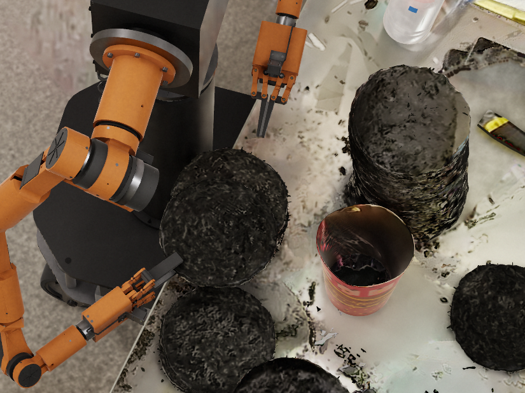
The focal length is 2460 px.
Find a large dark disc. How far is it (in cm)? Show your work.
Pixel: (238, 232)
Edge pixels: (162, 218), (275, 248)
Apparent size = √((275 − 162)² + (248 − 218)²) = 117 px
Real size ≈ 20.9 cm
Depth = focal length × real size ÷ apparent size = 2460 × 20.9 ÷ 117 = 439.4 cm
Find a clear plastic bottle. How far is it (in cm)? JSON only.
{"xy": [405, 23], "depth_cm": 458.6}
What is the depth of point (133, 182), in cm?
380.9
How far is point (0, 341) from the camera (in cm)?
432.6
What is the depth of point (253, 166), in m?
4.440
